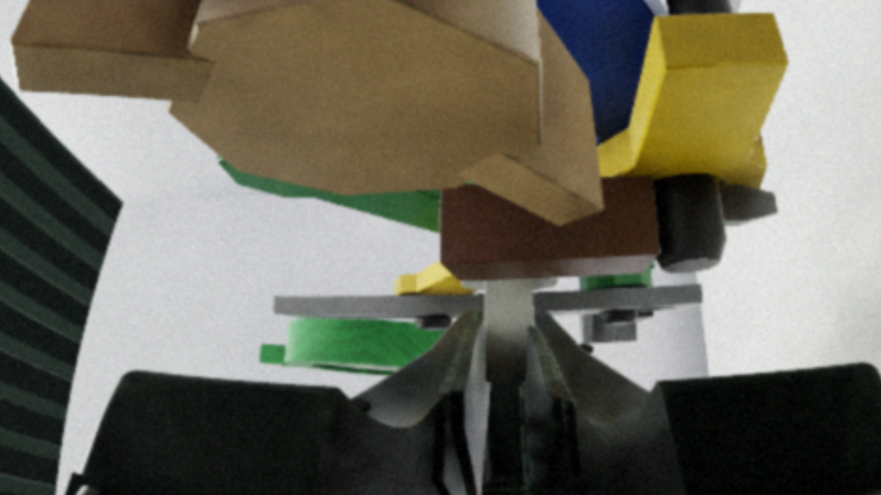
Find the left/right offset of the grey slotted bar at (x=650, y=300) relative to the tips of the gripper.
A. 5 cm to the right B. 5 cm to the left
A

